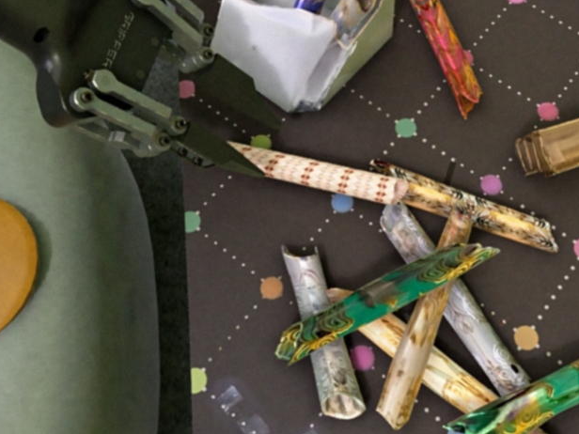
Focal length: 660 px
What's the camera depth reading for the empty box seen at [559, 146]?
roughly 0.384 m

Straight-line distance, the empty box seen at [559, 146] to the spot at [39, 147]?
roughly 0.334 m

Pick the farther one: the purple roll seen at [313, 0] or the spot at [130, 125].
the purple roll seen at [313, 0]

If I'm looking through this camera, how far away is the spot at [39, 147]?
roughly 0.453 m

